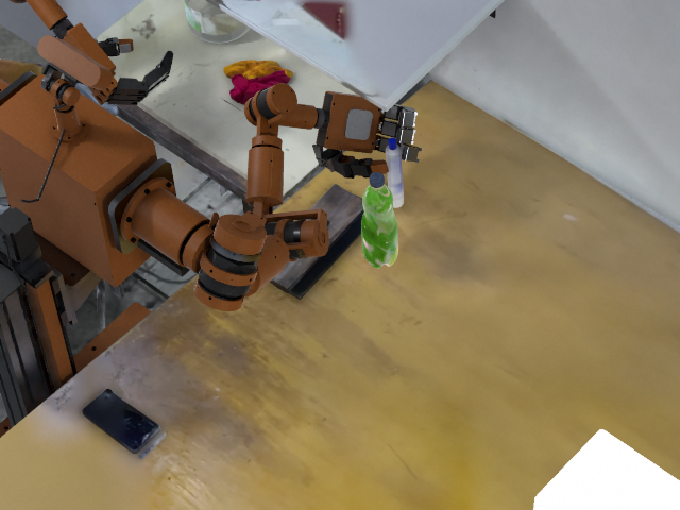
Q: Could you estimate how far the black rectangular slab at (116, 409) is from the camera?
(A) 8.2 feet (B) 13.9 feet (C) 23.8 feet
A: (B) 13.9 feet
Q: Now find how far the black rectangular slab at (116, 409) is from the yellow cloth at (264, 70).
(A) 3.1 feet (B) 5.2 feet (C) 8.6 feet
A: (A) 3.1 feet
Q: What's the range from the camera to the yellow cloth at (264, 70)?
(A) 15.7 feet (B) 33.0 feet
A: (A) 15.7 feet
